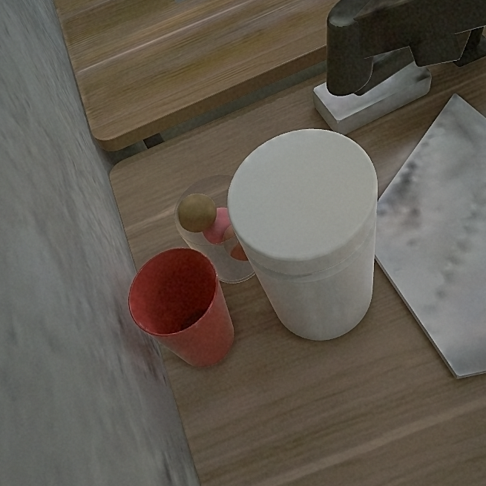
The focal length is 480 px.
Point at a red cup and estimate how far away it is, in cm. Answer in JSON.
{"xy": [190, 302], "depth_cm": 51.0}
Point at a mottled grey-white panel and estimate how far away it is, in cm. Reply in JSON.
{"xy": [444, 224], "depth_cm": 51.8}
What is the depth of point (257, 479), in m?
0.435
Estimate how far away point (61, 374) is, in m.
0.281
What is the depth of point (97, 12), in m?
0.846
